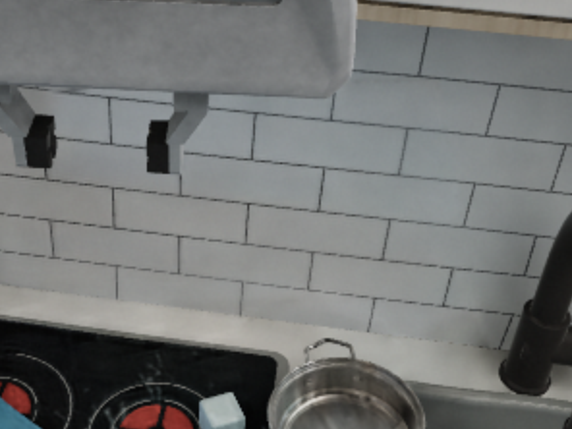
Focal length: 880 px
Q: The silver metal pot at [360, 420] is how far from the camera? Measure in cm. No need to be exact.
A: 61
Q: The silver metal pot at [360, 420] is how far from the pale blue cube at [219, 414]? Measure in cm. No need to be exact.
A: 10
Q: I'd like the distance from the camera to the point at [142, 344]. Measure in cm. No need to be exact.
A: 65
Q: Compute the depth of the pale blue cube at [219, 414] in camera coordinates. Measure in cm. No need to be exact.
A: 57
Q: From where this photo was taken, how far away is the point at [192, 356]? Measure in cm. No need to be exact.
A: 64
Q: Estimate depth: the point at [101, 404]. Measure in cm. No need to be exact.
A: 60
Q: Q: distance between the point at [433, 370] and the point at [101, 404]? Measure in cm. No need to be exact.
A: 24
